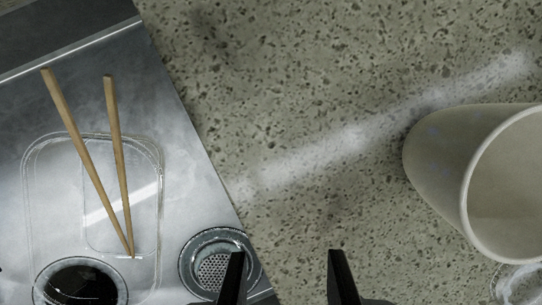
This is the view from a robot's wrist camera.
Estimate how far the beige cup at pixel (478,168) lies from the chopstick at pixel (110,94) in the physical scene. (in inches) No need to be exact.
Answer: 12 inches.
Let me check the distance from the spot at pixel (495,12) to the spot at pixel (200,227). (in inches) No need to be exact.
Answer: 15 inches.
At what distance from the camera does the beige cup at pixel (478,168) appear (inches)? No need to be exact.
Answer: 10 inches.
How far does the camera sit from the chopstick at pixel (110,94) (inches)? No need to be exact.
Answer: 10 inches.
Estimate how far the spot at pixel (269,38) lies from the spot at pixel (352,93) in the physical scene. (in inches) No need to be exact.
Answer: 3 inches.
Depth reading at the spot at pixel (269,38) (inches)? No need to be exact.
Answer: 9 inches.
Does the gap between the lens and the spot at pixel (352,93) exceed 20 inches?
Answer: Nope.
